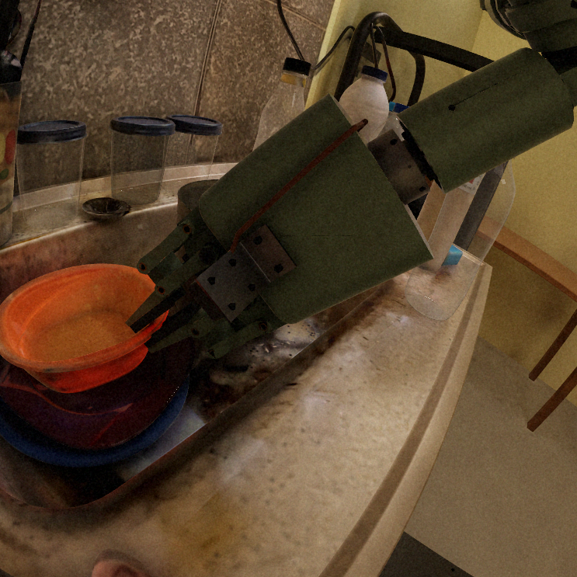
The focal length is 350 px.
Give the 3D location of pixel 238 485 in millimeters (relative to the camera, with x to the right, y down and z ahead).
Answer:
(-25, 102, 162)

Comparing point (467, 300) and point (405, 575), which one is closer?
point (467, 300)

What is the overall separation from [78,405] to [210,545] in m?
0.21

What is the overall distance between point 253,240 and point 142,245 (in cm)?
31.2

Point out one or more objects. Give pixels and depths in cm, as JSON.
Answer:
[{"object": "clear jar", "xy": [36, 169], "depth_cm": 27.9}]

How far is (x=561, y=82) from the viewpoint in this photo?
0.356 ft

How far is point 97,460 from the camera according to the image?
0.22 meters

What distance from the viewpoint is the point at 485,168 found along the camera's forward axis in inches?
5.76

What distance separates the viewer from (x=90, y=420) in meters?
0.24

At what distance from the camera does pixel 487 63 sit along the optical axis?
58.8 cm

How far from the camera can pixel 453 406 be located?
0.25m

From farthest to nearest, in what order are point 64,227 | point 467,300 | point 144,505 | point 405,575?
point 405,575
point 467,300
point 64,227
point 144,505

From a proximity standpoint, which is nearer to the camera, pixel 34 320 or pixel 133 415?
pixel 133 415

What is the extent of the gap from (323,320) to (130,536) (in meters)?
0.40

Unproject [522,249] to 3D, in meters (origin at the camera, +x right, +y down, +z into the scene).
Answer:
(1.191, -0.223, 1.540)

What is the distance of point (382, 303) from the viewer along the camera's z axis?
1.219ft

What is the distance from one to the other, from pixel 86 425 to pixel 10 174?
246 millimetres

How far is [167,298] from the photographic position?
0.23 meters
